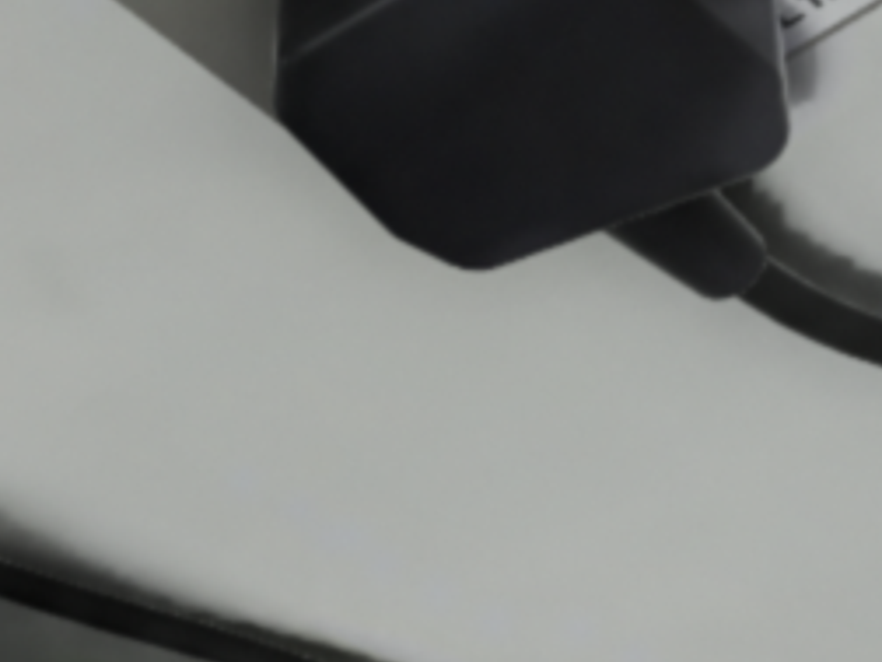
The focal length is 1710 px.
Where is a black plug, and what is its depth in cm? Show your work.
Location: (519, 29)
Edges: (273, 20), (787, 85)
Size in pixels = sqrt((787 - 273)^2 + (85 - 20)^2) = 518 px
Real size ≈ 5.7 cm
Distance = focal length * real size / size in pixels = 1710 * 5.7 / 518 = 18.8 cm
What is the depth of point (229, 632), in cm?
31.7
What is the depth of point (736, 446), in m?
0.27
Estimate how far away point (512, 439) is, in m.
0.27
